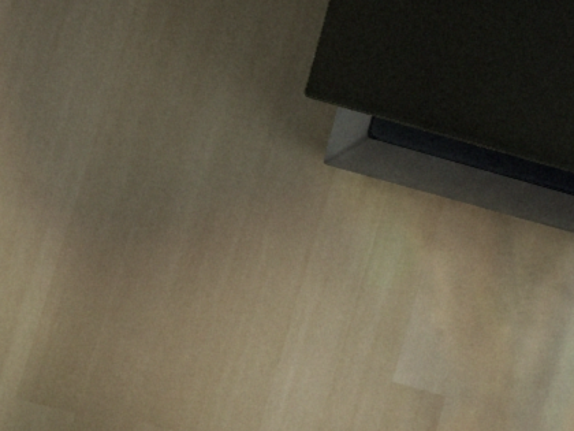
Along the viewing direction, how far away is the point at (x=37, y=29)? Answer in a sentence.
The camera is separated from the point at (x=37, y=29) by 0.368 m.
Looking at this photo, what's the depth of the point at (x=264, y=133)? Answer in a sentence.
The camera is separated from the point at (x=264, y=133) by 0.377 m.
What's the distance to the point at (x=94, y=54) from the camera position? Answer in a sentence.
Seen from the camera, the point at (x=94, y=54) lies at a depth of 0.370 m.
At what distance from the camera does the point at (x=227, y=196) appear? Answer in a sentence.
Looking through the camera, the point at (x=227, y=196) is about 0.377 m away.
